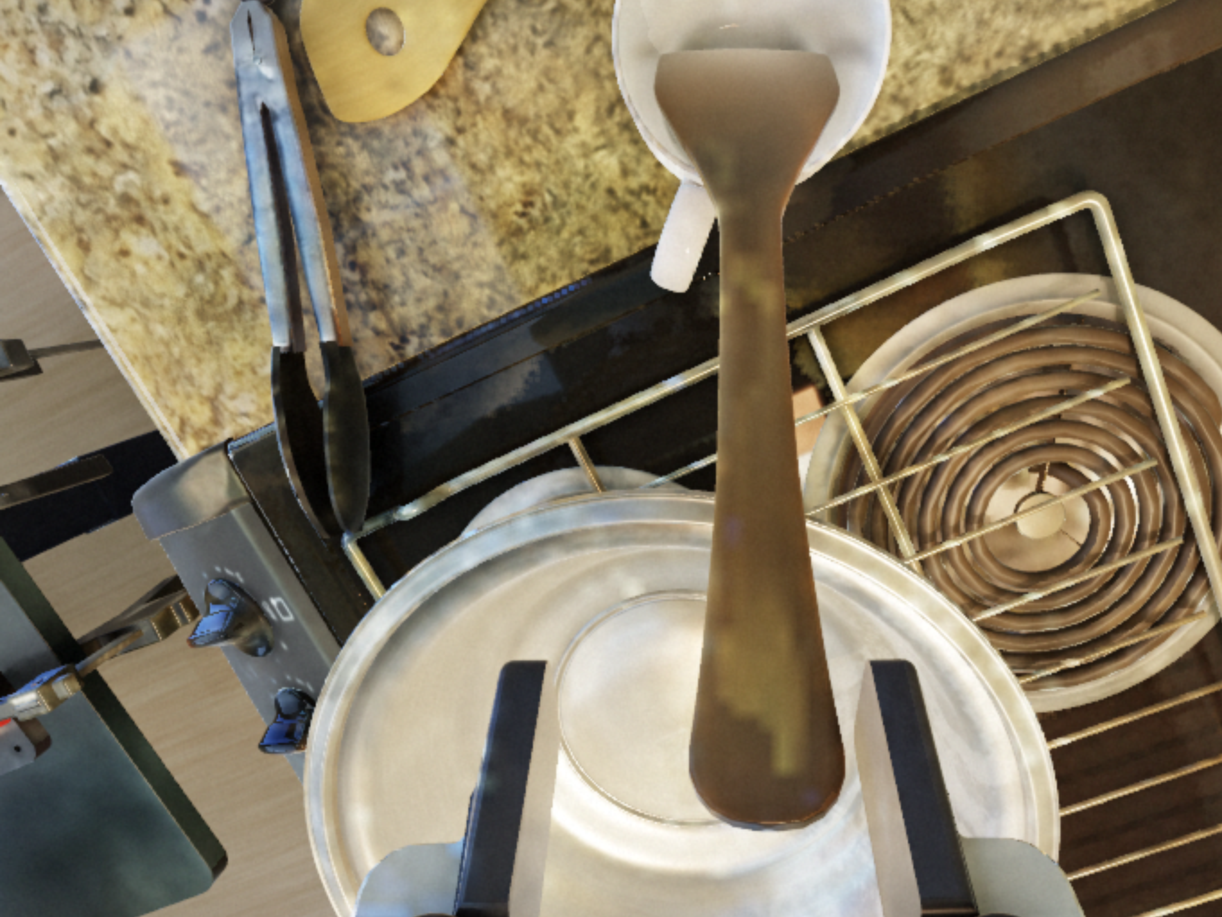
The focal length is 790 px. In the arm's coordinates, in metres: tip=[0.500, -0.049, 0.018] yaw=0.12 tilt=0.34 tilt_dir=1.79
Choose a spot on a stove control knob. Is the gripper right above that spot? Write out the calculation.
Stove control knob: pixel (244, 616)
Where the gripper would land: (707, 655)
Error right in the picture ≈ -0.261 m
Error up in the picture ≈ -0.135 m (measured parallel to the ground, though from here the point appears above the landing spot)
Picture right, in the arm's axes = (cos(yaw), sin(yaw)) = (cos(0.12), sin(0.12)) = (0.993, 0.120)
Picture up, in the arm's axes = (-sin(yaw), cos(yaw)) = (-0.120, 0.993)
Move = error right × picture right + error up × picture up = -0.261 × (0.993, 0.120) + (-0.135) × (-0.120, 0.993) = (-0.243, -0.165) m
New position = tip + move = (0.500, -0.049) + (-0.243, -0.165) = (0.257, -0.214) m
Length of the move = √((-0.243)² + (-0.165)²) = 0.294 m
Lined up (within 0.02 m)? 0.294 ≥ 0.02, so no
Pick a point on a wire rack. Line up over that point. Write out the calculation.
Wire rack: pixel (907, 279)
Where the gripper would land: (707, 655)
Error right in the picture ≈ 0.086 m
Error up in the picture ≈ 0.051 m
Picture right, in the arm's axes = (cos(yaw), sin(yaw)) = (cos(0.12), sin(0.12)) = (0.993, 0.120)
Picture up, in the arm's axes = (-sin(yaw), cos(yaw)) = (-0.120, 0.993)
Move = error right × picture right + error up × picture up = 0.086 × (0.993, 0.120) + 0.051 × (-0.120, 0.993) = (0.079, 0.061) m
New position = tip + move = (0.500, -0.049) + (0.079, 0.061) = (0.579, 0.012) m
Length of the move = √(0.079² + 0.061²) = 0.100 m
Lined up to begin with (within 0.02 m)? 0.100 ≥ 0.02, so no
